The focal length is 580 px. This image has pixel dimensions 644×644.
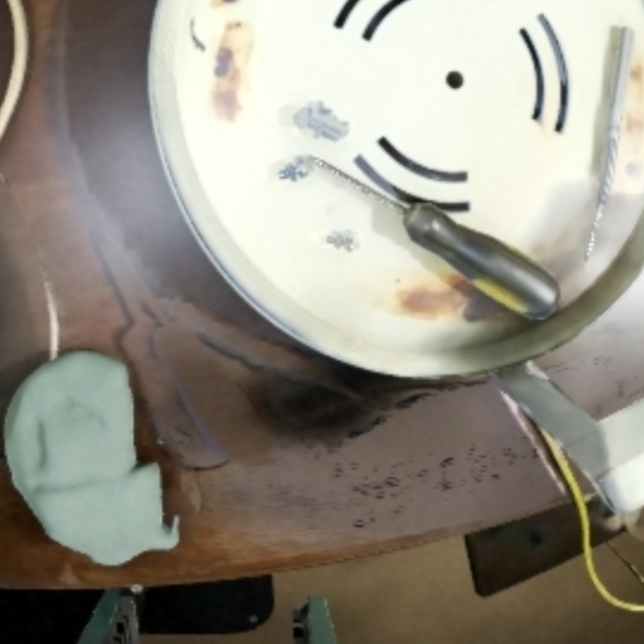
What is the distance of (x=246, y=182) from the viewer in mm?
265

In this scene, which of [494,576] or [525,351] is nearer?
[525,351]

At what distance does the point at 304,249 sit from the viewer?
0.28 m

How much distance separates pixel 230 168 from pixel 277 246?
4.4 centimetres

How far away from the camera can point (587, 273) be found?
29.9 centimetres

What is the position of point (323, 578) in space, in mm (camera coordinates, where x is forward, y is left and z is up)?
(1267, -13, -594)

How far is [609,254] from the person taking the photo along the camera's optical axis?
298mm

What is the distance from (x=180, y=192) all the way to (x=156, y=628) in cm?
78.9

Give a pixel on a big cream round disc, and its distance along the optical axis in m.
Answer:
(280,51), 0.250 m

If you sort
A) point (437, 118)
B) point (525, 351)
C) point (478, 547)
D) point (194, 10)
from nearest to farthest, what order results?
1. point (194, 10)
2. point (437, 118)
3. point (525, 351)
4. point (478, 547)

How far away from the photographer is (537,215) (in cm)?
28.7

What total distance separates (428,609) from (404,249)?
1.32 meters

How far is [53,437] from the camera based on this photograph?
0.27 m

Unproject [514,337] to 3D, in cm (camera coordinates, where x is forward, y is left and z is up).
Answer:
(30.1, -10.2, -1.0)

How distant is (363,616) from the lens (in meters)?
1.32

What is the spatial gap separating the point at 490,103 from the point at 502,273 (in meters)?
0.09

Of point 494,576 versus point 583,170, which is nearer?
point 583,170

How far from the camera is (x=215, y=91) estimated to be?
0.826 feet
